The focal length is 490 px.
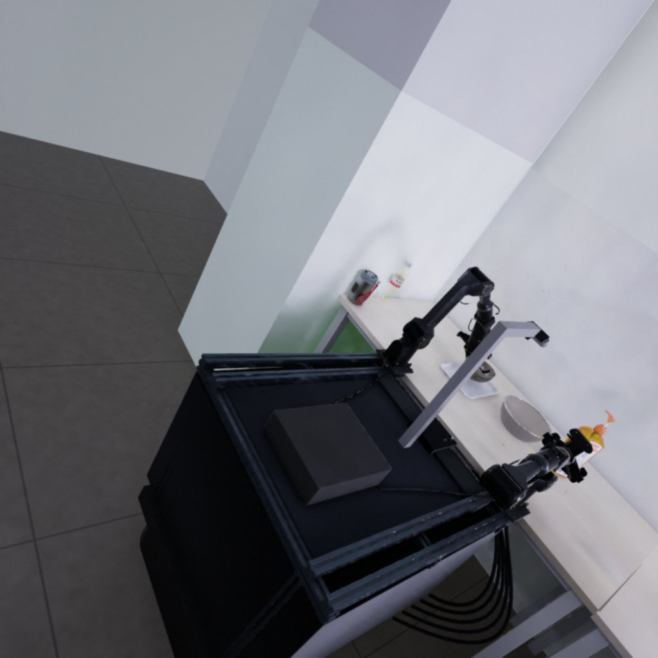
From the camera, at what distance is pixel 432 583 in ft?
5.145

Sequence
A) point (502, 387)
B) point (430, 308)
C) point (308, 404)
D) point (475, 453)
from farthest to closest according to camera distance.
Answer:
point (430, 308) → point (502, 387) → point (475, 453) → point (308, 404)

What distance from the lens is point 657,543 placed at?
1.782 metres

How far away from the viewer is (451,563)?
1.426m

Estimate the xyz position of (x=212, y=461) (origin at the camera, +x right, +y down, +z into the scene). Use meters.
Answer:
(-0.304, 0.345, 1.274)

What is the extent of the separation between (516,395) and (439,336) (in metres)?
0.426

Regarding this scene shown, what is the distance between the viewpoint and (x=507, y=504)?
117.7cm

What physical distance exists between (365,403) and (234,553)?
1.957 ft

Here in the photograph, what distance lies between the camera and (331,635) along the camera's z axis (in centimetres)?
113.1

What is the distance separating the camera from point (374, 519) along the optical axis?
1.198 metres

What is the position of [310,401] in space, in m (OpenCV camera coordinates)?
(-0.055, 0.212, 1.432)

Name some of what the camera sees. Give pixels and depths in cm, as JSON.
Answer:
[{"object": "grey cylindrical container", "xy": [365, 286], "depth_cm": 204.4}, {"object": "drink bottle", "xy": [394, 284], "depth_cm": 219.9}, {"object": "large grey bowl", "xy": [529, 425], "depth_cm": 196.6}, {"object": "dark flat box", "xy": [304, 442], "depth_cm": 118.2}]

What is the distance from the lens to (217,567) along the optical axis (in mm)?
1249

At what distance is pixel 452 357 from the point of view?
2158mm

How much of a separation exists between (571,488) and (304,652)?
117.5 centimetres

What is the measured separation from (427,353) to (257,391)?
95.5cm

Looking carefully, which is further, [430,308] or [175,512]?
[430,308]

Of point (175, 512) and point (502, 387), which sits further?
point (502, 387)
